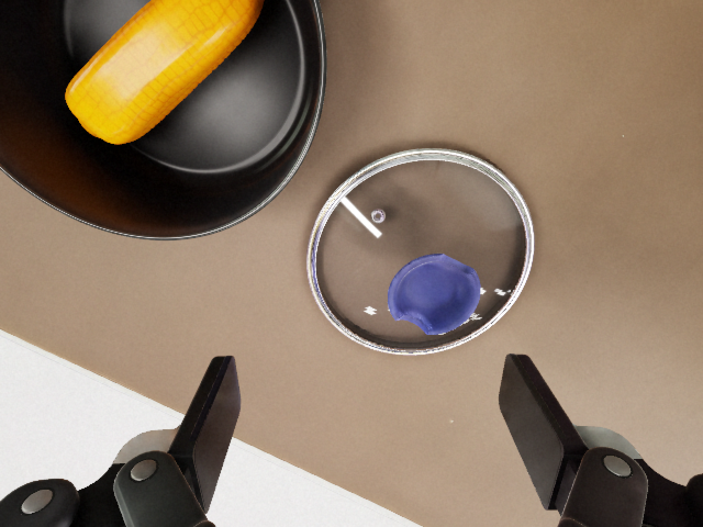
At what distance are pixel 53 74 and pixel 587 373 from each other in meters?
0.471

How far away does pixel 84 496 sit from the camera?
3.35 inches

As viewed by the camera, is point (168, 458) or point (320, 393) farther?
point (320, 393)

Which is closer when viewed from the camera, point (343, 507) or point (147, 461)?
point (147, 461)

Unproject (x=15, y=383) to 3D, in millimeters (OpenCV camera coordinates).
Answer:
(-294, 105, 354)

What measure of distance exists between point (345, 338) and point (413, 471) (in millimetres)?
188

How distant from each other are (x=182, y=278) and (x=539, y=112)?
0.929 feet

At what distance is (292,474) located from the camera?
423mm

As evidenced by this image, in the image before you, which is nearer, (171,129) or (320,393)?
(171,129)

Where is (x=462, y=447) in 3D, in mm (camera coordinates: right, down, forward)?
(114, 188, 413)

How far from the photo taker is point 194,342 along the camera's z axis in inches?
13.41

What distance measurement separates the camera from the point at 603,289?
1.100 feet

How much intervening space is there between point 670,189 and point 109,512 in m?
0.372

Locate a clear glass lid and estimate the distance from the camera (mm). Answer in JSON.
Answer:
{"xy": [388, 253], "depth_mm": 284}

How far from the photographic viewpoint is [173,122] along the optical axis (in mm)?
261

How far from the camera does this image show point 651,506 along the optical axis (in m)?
0.083

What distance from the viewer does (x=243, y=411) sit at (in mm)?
378

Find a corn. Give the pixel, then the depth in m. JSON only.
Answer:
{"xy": [121, 81], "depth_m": 0.216}

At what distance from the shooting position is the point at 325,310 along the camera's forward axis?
1.047 feet
